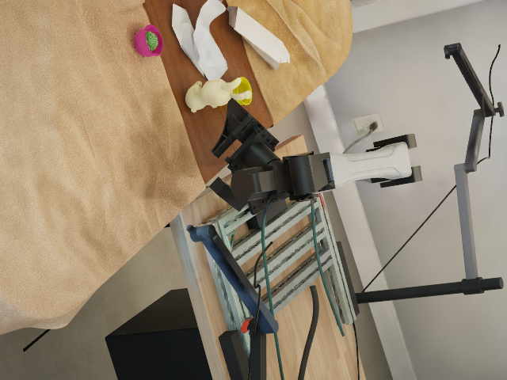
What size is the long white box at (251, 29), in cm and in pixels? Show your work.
Real size ≈ 18.1 cm
Opposite edges: (228, 6), (285, 62)
Apparent size = sqrt((285 - 228)^2 + (62 - 6)^2) = 80 px
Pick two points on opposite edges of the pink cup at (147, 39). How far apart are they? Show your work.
Real size ≈ 5.8 cm
Opposite edges: (146, 25), (149, 56)
Apparent size = sqrt((149 - 146)^2 + (56 - 25)^2) = 31 px
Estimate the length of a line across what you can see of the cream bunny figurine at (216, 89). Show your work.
Real size ≈ 5.4 cm
Opposite edges: (214, 79), (220, 105)
Apparent size = sqrt((220 - 214)^2 + (105 - 79)^2) = 27 px
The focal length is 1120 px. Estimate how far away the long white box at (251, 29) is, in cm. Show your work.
Distance from the camera = focal length * real size / apparent size = 1120 * 18.1 / 80 = 253.4 cm
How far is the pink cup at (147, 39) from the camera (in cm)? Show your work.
Distance from the camera = focal length * real size / apparent size = 1120 * 5.8 / 31 = 209.5 cm
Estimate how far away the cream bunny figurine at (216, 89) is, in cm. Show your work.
Distance from the camera = focal length * real size / apparent size = 1120 * 5.4 / 27 = 224.0 cm
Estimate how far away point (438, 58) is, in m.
3.993
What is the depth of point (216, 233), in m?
1.906
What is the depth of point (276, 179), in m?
1.976
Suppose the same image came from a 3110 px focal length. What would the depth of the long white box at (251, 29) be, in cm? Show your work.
Distance from the camera = focal length * real size / apparent size = 3110 * 18.1 / 80 = 703.6 cm
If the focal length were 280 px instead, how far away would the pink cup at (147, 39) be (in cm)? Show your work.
Distance from the camera = focal length * real size / apparent size = 280 * 5.8 / 31 = 52.4 cm
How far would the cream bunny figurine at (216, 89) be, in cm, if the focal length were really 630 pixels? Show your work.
Distance from the camera = focal length * real size / apparent size = 630 * 5.4 / 27 = 126.0 cm
